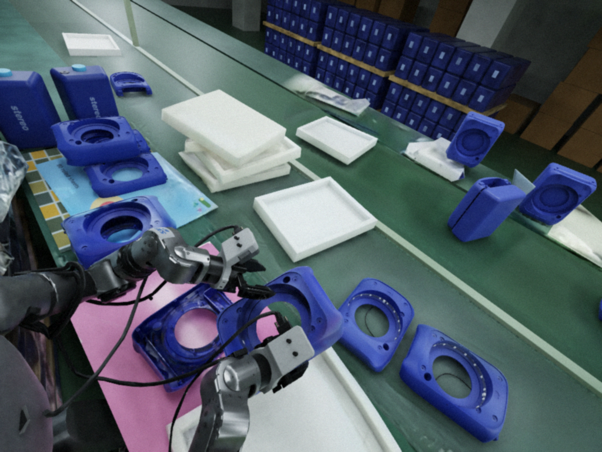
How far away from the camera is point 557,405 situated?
2.281 feet

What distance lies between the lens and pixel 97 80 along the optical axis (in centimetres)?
102.9

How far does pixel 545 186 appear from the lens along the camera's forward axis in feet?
3.942

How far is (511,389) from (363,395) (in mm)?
427

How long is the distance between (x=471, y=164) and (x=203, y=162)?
1286 mm

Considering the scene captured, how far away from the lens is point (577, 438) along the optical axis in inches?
25.49

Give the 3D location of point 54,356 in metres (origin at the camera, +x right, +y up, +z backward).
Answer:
(-1.038, -0.552, -1.173)

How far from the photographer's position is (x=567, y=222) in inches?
51.05

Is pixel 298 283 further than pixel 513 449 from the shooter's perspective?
No

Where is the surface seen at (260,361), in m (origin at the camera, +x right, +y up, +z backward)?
(-0.061, -0.202, -0.417)

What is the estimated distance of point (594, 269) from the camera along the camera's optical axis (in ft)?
3.625

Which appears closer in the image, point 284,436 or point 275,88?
point 284,436

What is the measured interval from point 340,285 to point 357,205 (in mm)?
336

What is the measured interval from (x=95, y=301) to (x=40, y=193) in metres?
0.638

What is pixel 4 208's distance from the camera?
2.297 ft

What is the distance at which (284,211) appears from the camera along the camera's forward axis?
995mm

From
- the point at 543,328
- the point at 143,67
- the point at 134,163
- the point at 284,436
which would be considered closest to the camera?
the point at 284,436
